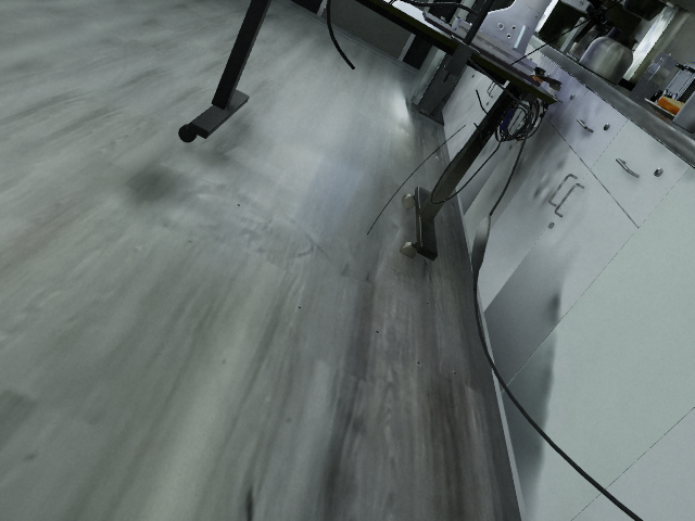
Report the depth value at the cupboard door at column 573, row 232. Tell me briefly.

1.58 meters or so.

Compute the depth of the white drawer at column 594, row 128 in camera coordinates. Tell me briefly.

1.75 meters from the camera.

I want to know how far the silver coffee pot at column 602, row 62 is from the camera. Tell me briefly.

Looks like 2.09 meters.

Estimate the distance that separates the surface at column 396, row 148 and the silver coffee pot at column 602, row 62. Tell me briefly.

I get 1.43 meters.

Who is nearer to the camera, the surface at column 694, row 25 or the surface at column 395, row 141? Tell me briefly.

It's the surface at column 694, row 25.

